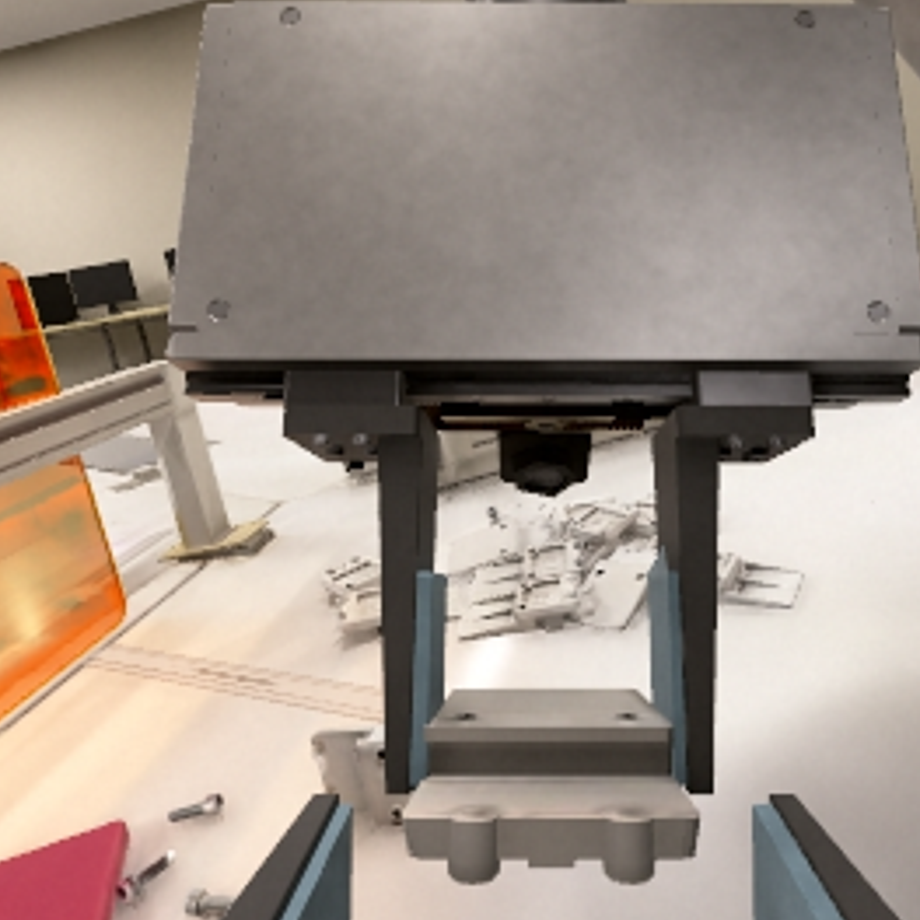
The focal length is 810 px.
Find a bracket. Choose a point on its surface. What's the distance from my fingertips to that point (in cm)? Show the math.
Where the fingertips would meet: at (554, 892), depth ≈ 12.7 cm
Bracket: at (589, 757), depth ≈ 15.0 cm
Ahead = object depth − fingertip depth = 15.0 − 12.7 = 2.3 cm
Right of the fingertips ≈ 0.7 cm
Down from the fingertips ≈ -1.1 cm
Total distance = √(ahead² + right² + down²) = √(2.3² + 0.7² + (-1.1)²) = 2.6 cm
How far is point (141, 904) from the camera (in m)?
0.356
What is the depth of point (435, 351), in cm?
15.8
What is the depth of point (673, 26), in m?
0.177
